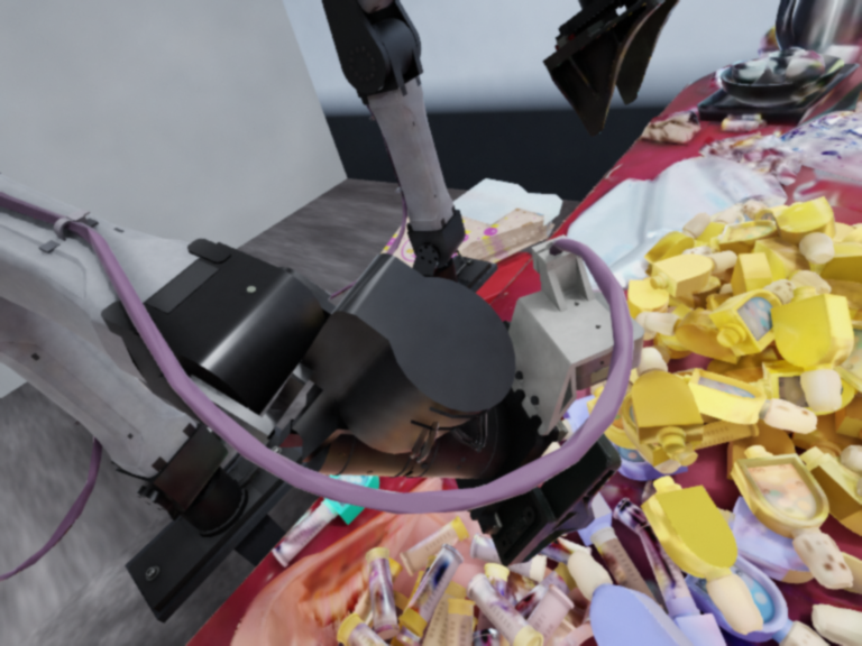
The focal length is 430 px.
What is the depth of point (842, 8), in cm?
103.3
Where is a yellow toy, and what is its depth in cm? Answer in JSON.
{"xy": [684, 273], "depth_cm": 55.4}
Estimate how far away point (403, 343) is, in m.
0.15
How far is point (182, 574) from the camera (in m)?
0.47
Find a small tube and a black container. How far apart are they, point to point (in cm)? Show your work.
Small tube: pixel (452, 531), depth: about 42.9 cm
Black container: pixel (805, 84), depth: about 91.5 cm
Gap across the image: about 105.1 cm
Depth gap = 91.5 - 42.9 = 48.6 cm
Straight-line distance = sqrt(gap across the image^2 + depth gap^2) = sqrt(105.1^2 + 48.6^2) = 115.8 cm
